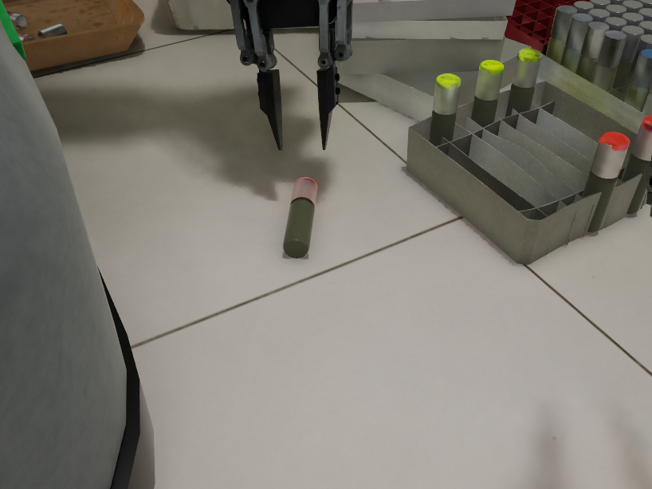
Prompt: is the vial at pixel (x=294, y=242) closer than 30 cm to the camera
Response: no

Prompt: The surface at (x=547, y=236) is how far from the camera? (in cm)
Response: 51.2 cm

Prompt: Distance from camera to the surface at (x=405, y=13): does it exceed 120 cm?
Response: no

